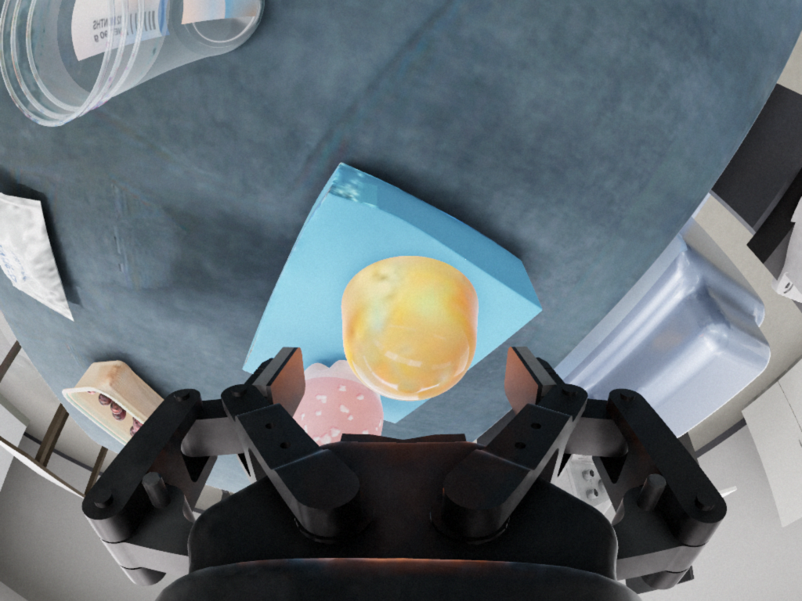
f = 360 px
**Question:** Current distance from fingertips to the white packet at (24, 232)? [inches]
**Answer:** 13.4 inches away.

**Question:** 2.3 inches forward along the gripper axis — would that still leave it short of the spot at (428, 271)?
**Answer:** no

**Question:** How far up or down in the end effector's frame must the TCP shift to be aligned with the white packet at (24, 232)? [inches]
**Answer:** It's 2.9 inches up in the gripper's frame.

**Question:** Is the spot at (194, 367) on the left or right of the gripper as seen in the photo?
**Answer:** left

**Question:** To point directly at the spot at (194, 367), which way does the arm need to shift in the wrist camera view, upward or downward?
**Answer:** Down, as the camera sees it.

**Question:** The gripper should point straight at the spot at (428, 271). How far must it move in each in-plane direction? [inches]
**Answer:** That's 0.4 inches right and 1.3 inches up.

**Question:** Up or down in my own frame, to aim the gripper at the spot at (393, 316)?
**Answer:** The gripper should go up.

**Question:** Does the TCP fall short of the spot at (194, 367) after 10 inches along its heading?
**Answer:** no

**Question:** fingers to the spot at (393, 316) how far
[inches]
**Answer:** My estimate: 0.8 inches.

